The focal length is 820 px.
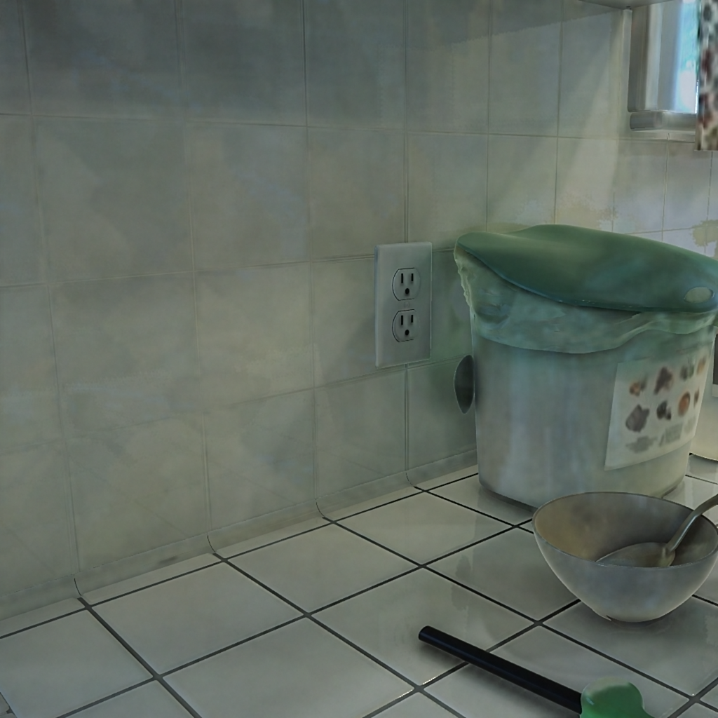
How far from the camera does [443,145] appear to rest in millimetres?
774

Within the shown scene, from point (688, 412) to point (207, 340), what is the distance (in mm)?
440

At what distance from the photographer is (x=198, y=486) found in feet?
2.162

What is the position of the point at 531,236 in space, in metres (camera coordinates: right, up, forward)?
(0.169, 0.120, 0.804)

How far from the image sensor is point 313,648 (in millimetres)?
524

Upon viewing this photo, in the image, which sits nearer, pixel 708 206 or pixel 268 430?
pixel 268 430

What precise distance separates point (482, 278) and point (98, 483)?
0.349 metres

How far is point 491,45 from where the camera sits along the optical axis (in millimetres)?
794

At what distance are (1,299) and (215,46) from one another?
0.798 feet

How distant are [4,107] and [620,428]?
1.729ft

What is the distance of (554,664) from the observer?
0.503 m

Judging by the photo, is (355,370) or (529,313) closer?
(529,313)

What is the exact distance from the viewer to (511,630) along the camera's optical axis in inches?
21.33

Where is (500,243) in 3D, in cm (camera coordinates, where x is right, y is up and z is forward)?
(12.8, 10.5, 74.2)

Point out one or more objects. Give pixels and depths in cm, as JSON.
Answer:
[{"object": "green lighter", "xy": [616, 691], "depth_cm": 44.3}]

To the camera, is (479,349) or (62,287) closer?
(62,287)

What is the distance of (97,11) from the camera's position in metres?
0.551

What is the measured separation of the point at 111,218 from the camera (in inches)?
22.81
